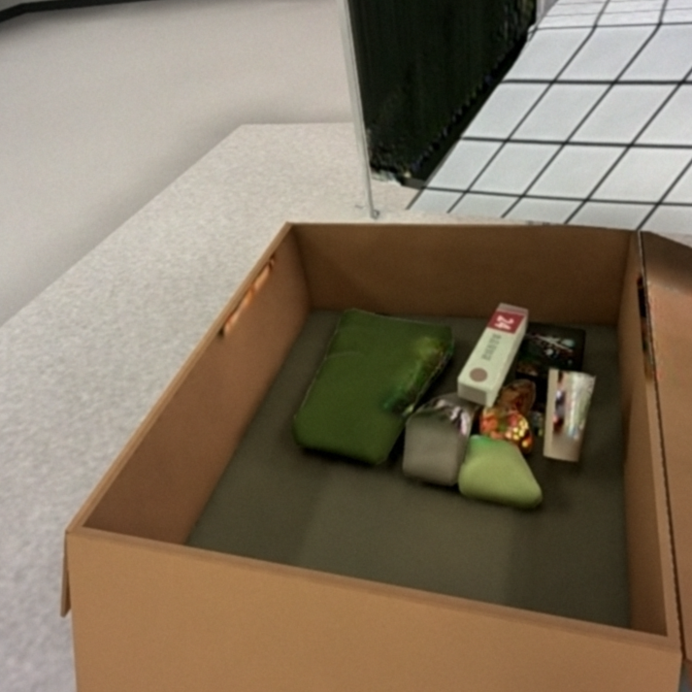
- Depth reading at the light green packet at pixel [482, 473], in mm?
- 556 mm
- Which is nearer in depth, the spot at pixel [434, 335] or the small grey packet at pixel [433, 462]?
- the small grey packet at pixel [433, 462]
- depth of the long white box at pixel [491, 363]
Use mm.
- 617 mm
- Camera-to-dark green bag at pixel [358, 388] range, in mm?
- 653 mm
